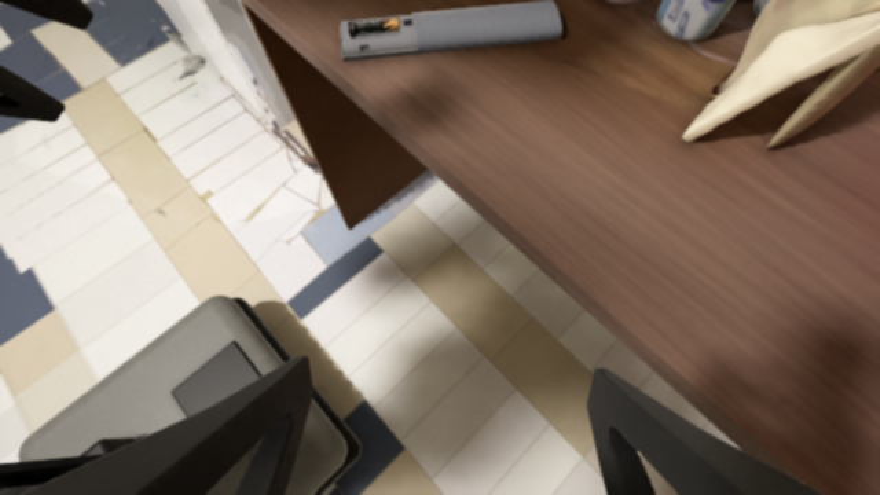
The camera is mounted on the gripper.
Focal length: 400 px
[request] Distance from the jaw tips to the small jar at x=699, y=25 along the approach axis? No need to be exact.
[reply] 33 cm.
[request] What distance along the pointing axis separates the jaws from the beige pouch at x=821, y=51? No need to be exact.
[reply] 20 cm.
[request] What is the forward (approach-axis) distance from the jaw tips to the spot at pixel x=851, y=63? No need to be exact.
[reply] 20 cm.
[request] Determine the axial distance between the fingertips and the spot at pixel x=769, y=371. No need to be exact.
[reply] 12 cm.
[request] Do I correct left or right to get aligned with the small jar at x=699, y=25?
[reply] Right.
